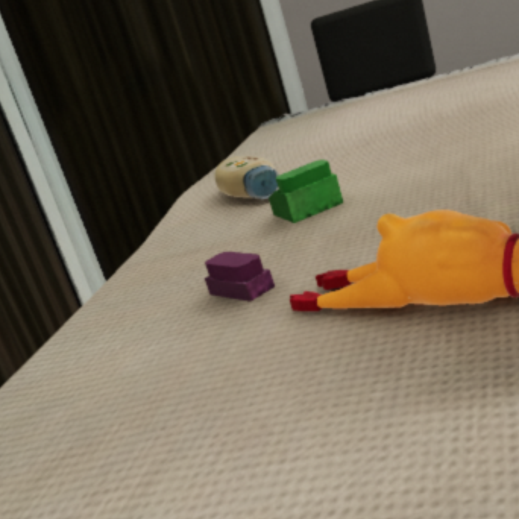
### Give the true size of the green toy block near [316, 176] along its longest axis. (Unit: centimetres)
The object referred to as the green toy block near [316, 176] is roughly 8.7 cm long.

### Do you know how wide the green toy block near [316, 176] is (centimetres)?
A gripper closing on the green toy block near [316, 176] needs an opening of about 5.6 cm.

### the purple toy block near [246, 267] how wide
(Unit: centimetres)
The true width of the purple toy block near [246, 267] is 4.7 cm.

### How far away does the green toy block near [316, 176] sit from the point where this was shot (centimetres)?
Relative to the camera, the green toy block near [316, 176] sits at a depth of 95.1 cm.

